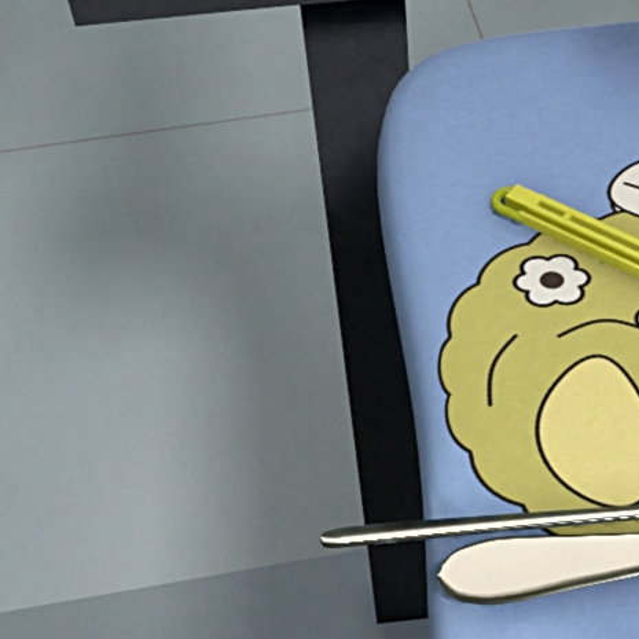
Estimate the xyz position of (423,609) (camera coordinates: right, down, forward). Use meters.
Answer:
(0.070, 0.195, 0.888)

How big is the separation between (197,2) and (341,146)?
10.5cm

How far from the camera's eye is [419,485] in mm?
782

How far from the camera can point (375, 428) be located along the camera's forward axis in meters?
0.739

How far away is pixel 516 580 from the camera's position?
31.8 cm

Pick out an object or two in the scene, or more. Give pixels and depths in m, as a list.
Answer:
- silver fork (570,559): 0.319 m

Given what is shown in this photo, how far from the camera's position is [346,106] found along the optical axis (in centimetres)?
57.5

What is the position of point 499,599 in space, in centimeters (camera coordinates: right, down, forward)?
(4.3, 6.7, 31.6)

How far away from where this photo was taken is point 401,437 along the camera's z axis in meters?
0.747

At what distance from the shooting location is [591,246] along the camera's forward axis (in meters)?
0.392

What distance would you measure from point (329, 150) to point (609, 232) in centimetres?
22.1

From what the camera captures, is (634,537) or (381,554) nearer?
(634,537)

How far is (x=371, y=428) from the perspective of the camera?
739 millimetres

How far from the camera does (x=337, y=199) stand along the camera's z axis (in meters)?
0.613

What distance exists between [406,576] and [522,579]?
0.547m
